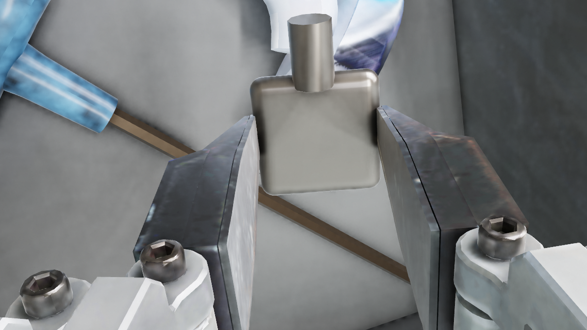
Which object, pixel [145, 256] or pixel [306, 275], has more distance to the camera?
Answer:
pixel [306, 275]
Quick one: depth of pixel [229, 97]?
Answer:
280 millimeters
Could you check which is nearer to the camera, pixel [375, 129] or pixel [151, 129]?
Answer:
pixel [375, 129]
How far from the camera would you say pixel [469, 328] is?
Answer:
70 millimeters
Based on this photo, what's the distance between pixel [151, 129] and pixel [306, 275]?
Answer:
128 millimeters
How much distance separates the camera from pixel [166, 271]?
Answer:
67 millimeters
